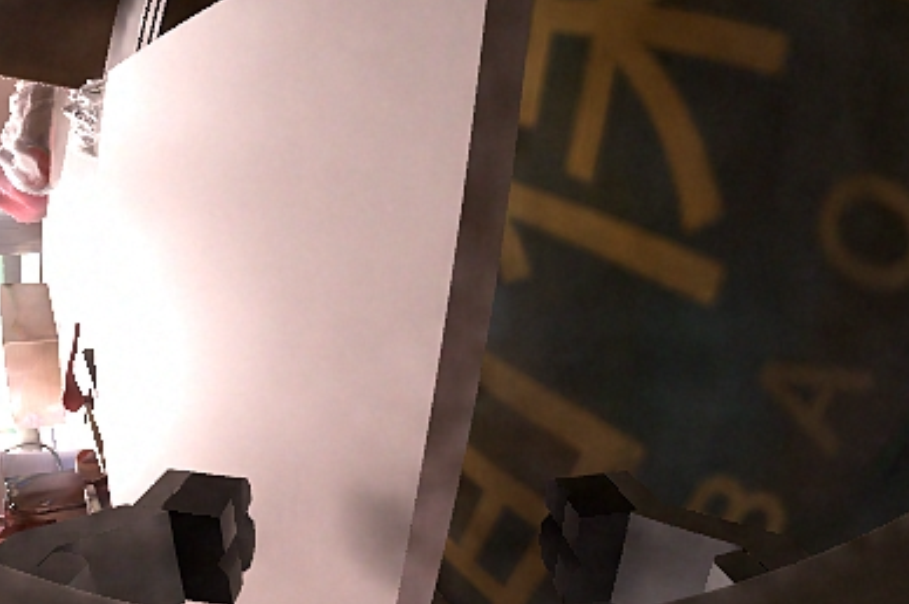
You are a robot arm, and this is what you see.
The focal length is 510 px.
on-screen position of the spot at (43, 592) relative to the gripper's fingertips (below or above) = Below.
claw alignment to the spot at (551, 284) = Right 4.0 centimeters and up 3.8 centimeters.
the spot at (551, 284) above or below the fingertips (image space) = Above.
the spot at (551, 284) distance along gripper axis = 4.6 centimeters.
